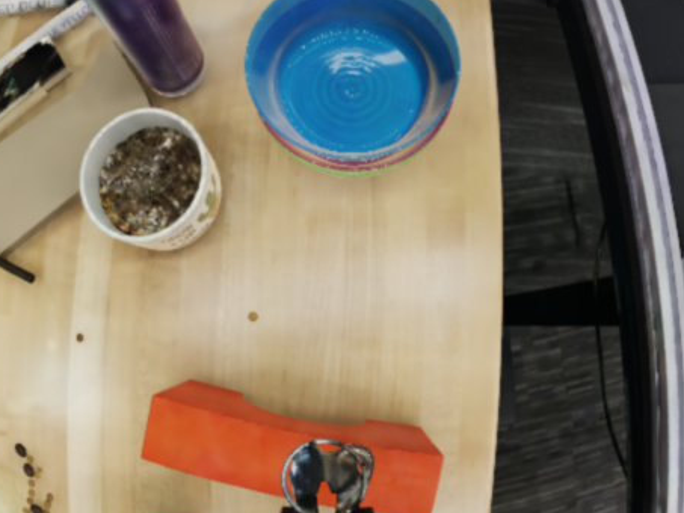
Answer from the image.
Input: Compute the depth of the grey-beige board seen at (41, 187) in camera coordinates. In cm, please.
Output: about 32.6 cm
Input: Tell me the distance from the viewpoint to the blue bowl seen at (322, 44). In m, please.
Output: about 0.314 m
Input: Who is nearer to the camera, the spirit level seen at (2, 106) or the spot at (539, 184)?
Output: the spirit level seen at (2, 106)
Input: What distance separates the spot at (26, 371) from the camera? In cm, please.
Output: about 32.2 cm
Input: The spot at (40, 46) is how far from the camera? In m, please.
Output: about 0.334 m
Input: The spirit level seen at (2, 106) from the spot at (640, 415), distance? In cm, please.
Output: about 55.8 cm
